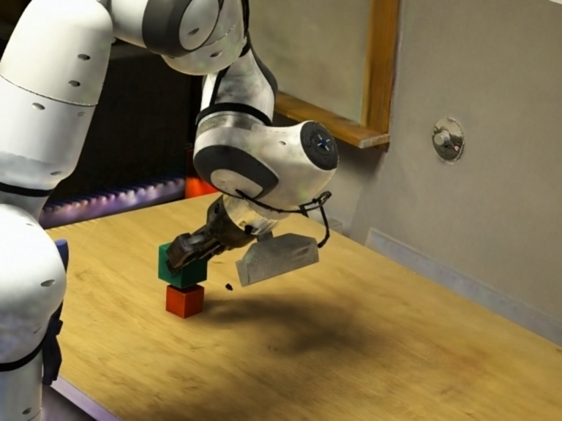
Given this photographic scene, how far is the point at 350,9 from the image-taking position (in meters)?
3.280

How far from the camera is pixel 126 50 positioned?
10.221ft

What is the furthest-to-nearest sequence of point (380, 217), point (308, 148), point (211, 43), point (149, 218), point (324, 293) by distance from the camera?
point (380, 217)
point (149, 218)
point (324, 293)
point (308, 148)
point (211, 43)

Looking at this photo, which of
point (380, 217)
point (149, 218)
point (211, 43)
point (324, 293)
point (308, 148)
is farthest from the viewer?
point (380, 217)

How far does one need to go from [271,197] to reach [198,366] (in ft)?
0.857

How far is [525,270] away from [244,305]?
25.92 inches

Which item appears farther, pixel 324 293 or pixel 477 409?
pixel 324 293

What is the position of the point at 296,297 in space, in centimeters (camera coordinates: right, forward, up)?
(2.2, 266.9, -12.8)

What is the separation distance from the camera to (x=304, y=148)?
2.295 metres

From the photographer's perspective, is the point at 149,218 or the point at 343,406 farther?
the point at 149,218

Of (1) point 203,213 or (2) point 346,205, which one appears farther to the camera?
(2) point 346,205

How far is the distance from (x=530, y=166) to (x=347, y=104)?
1.456ft

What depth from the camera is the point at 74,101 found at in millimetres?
1913

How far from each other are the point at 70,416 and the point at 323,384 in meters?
0.344

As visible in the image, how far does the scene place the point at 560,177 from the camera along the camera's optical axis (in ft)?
9.795

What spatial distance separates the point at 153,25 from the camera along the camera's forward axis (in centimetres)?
192.7

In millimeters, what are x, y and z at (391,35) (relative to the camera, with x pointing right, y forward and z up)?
(196, 3208, 311)

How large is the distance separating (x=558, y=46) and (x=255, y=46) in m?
0.770

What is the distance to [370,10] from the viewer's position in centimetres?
322.6

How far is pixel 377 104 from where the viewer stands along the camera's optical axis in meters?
3.260

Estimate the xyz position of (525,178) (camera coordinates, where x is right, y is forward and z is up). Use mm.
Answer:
(413, 3045, 54)

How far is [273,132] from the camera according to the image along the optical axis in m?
2.304

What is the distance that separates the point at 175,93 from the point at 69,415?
922mm
